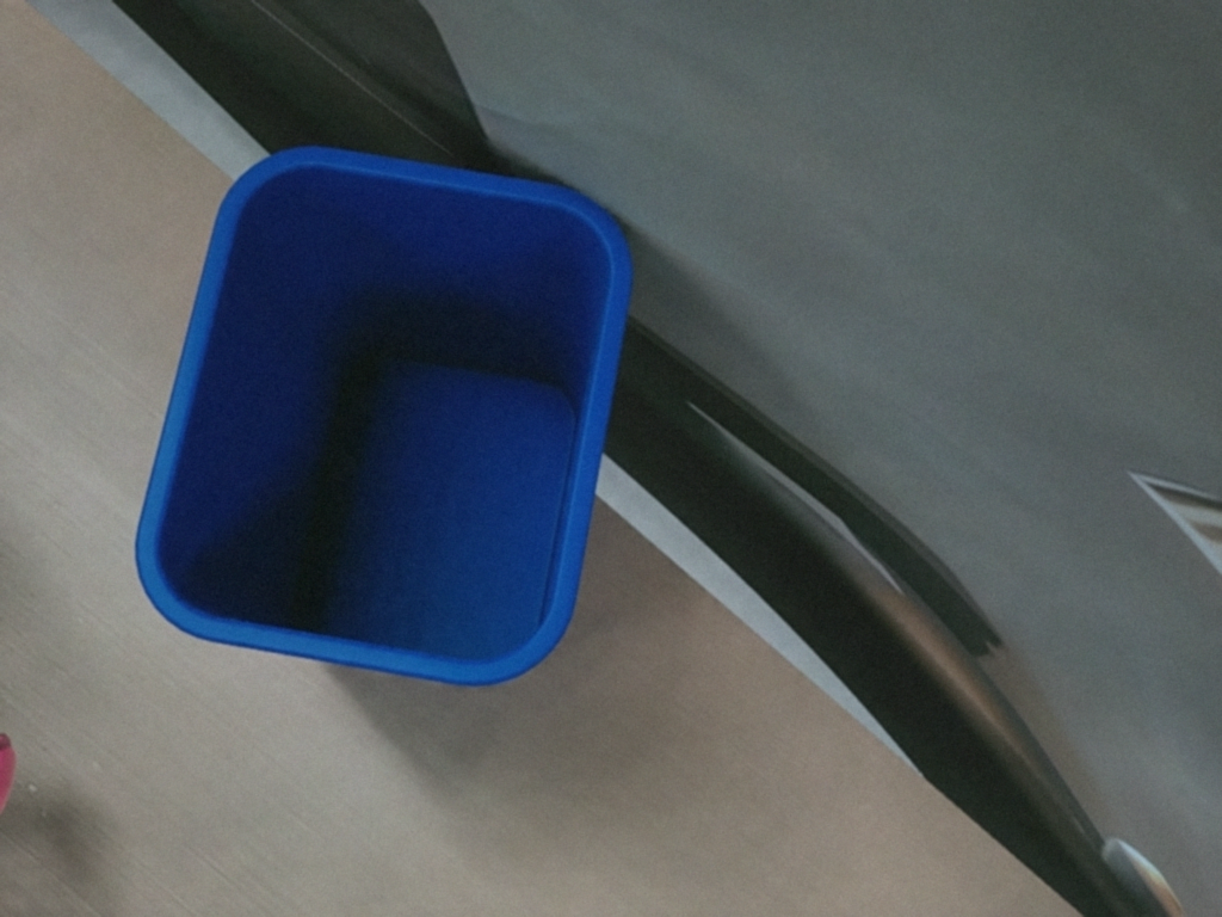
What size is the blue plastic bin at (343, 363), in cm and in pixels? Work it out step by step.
True span: about 24.0 cm
Opposite edges: (338, 664), (428, 163)
Span in the image = sqrt((428 - 338)^2 + (664 - 163)^2) = 509 px
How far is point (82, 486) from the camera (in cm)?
93.4
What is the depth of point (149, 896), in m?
0.875
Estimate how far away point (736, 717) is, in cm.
90.6
